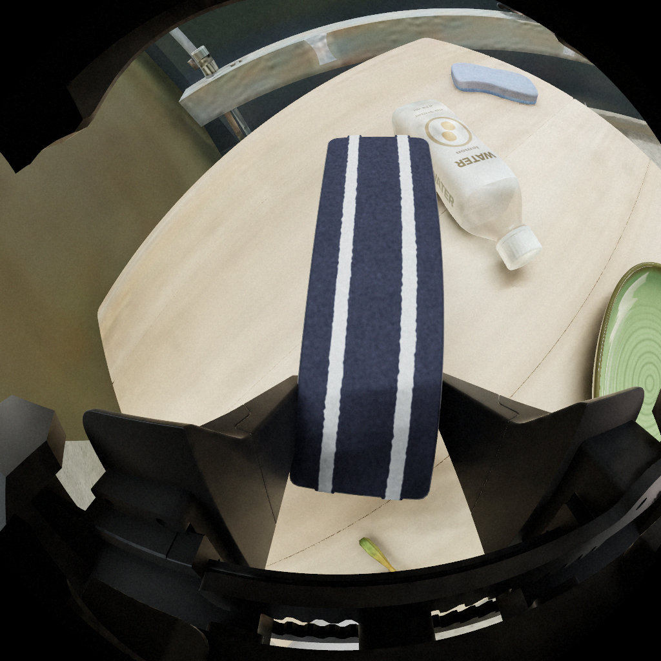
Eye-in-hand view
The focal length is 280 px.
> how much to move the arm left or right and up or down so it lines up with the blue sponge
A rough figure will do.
Right 23cm, then up 30cm.
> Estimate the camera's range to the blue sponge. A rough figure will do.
20cm.
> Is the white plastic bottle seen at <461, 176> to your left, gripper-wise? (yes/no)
No.
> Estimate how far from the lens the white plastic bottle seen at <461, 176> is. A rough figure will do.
16cm.
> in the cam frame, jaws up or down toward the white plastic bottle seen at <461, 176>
Up.
